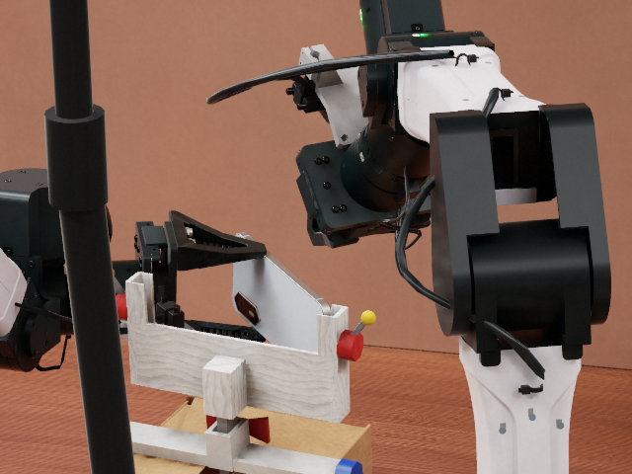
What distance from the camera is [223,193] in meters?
2.261

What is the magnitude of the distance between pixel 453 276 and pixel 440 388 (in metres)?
0.817

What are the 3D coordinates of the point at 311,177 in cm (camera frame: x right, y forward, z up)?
(-0.3, 176.9, 4.2)

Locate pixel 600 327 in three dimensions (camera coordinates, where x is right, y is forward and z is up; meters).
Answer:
(0.252, 2.225, -0.080)

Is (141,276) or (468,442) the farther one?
(468,442)

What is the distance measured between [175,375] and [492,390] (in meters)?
0.404

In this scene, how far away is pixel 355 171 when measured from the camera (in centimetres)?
175.2

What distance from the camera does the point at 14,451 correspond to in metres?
2.107

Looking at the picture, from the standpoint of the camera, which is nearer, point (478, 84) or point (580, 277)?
point (580, 277)

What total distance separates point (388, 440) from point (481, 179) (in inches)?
29.08

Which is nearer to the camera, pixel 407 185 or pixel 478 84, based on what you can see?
pixel 478 84

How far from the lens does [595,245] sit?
1.409 metres

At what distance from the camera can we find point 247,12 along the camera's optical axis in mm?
2188

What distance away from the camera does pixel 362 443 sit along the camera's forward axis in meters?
1.805

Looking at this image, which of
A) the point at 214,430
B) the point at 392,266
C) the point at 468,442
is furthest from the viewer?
the point at 392,266

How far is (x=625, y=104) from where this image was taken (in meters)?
2.139

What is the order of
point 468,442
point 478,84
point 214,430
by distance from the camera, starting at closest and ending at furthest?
point 478,84
point 214,430
point 468,442

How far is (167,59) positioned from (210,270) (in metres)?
0.203

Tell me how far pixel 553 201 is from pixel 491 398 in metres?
0.786

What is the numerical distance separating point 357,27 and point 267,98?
0.109 meters

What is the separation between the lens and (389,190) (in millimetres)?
1744

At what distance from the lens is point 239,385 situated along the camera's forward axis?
1.735 meters

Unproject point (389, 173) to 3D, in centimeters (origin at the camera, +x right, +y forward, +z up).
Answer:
(5.0, 172.5, 4.4)
